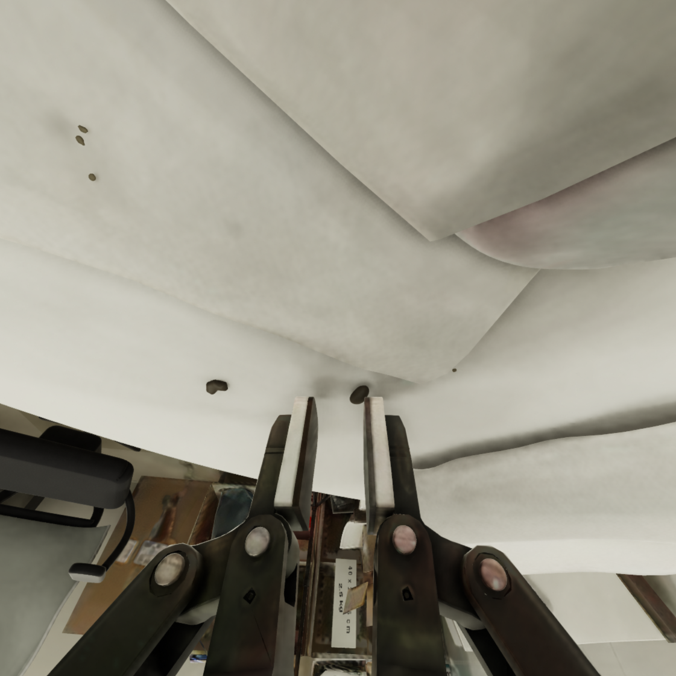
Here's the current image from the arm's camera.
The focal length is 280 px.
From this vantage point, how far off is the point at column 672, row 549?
147mm
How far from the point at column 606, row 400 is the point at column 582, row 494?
39mm
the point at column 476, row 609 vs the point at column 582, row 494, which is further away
the point at column 582, row 494
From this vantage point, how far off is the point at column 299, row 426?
88mm
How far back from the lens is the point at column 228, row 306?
59mm
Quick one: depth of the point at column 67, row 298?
91mm
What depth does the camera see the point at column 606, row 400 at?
106mm
